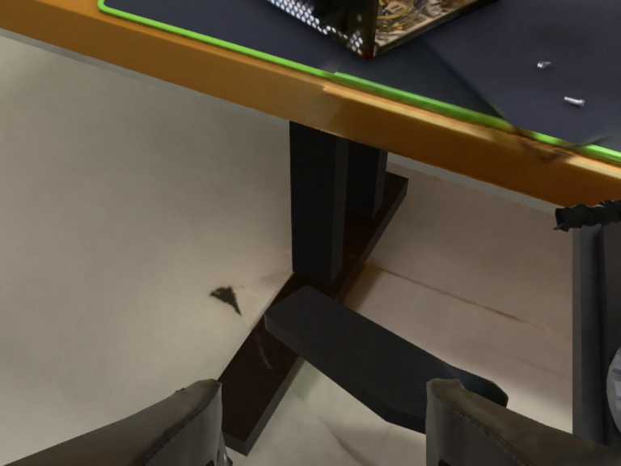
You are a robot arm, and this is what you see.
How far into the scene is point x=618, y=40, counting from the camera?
Point x=618, y=40 sits about 46.2 cm away.
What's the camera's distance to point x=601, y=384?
25.6 cm from the camera.
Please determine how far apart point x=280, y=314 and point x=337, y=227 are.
70.0 cm
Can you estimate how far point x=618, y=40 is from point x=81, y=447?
About 48.2 cm.
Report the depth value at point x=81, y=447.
Its depth is about 6.7 cm.
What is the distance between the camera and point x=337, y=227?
119.1 cm from the camera.
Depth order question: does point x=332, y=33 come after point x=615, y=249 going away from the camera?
yes
